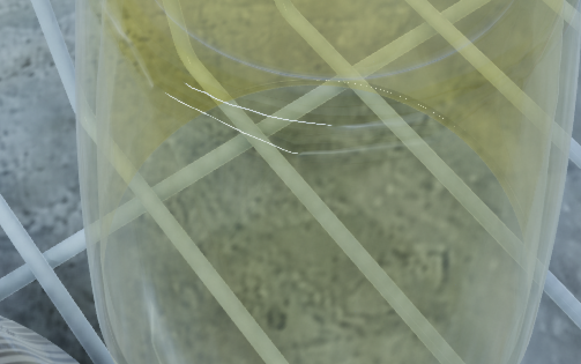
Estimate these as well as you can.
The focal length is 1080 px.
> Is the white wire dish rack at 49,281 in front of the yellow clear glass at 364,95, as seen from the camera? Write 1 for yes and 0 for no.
0
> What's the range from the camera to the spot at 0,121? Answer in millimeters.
I'd estimate 255 millimetres.
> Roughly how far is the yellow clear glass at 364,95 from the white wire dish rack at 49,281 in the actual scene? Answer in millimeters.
About 107 millimetres, straight-line.
